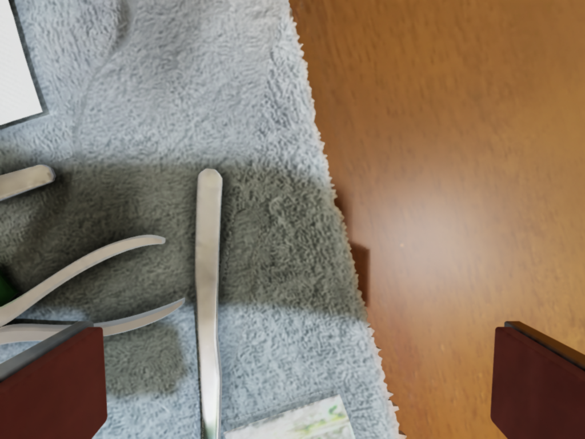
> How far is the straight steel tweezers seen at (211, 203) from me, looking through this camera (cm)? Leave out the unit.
10.6
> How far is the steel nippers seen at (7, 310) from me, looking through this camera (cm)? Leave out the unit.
10.8
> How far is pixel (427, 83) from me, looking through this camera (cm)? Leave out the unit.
11.6
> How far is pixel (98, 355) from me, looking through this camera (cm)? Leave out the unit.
6.7
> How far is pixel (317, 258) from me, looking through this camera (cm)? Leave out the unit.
10.8
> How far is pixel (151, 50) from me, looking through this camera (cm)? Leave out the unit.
10.8
